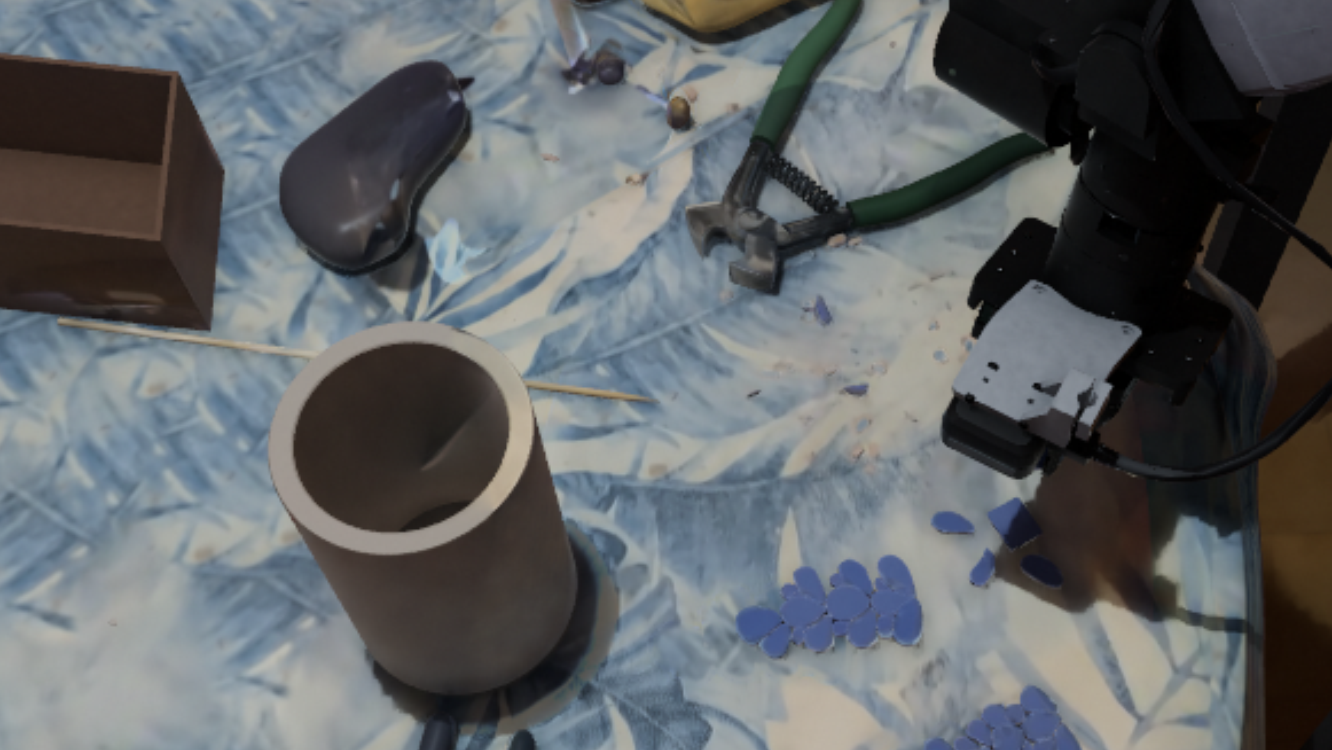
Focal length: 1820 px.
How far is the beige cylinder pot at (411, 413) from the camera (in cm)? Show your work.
True size ≈ 9.7 cm
Edges: (309, 548), (550, 468)
Size in pixels = √((550 - 309)² + (548 - 468)²) = 254 px
Distance from the camera = focal length × true size / size in pixels = 1820 × 9.7 / 254 = 69.5 cm
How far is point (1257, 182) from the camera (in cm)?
127.3
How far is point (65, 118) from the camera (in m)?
0.910
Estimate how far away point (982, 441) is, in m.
0.727
